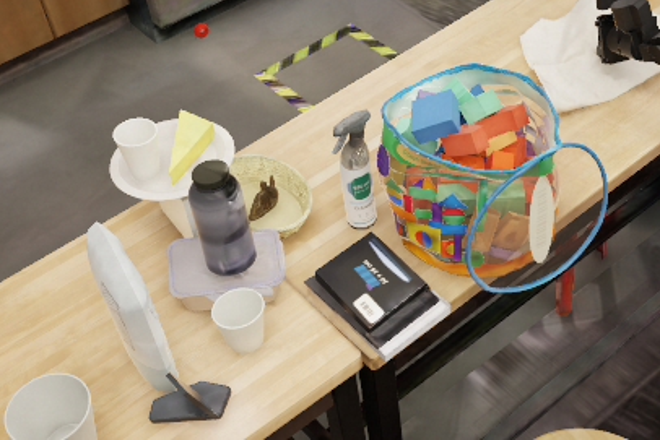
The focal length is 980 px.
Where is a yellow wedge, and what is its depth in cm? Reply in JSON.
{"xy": [187, 133], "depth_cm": 180.3}
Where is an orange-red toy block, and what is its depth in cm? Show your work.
Location: (470, 143)
Edge pixels: (443, 150), (526, 115)
Span in pixels = √((526 − 443)² + (150 − 115)²) = 90 px
Real span ≈ 16.2 cm
Depth = focal length × real span ÷ span in pixels = 980 × 16.2 ÷ 90 = 176.4 cm
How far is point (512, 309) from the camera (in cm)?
255.1
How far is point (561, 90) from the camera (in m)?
2.050
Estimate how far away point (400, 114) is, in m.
1.763
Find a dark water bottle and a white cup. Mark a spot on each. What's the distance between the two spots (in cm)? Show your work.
Dark water bottle: pixel (230, 245), depth ≈ 167.3 cm
White cup: pixel (134, 153), depth ≈ 172.6 cm
Gap in the image plane ≈ 23.7 cm
Depth gap = 172.6 − 167.3 = 5.3 cm
Distance = √(gap in the image plane² + depth gap²) = √(23.7² + 5.3²) = 24.3 cm
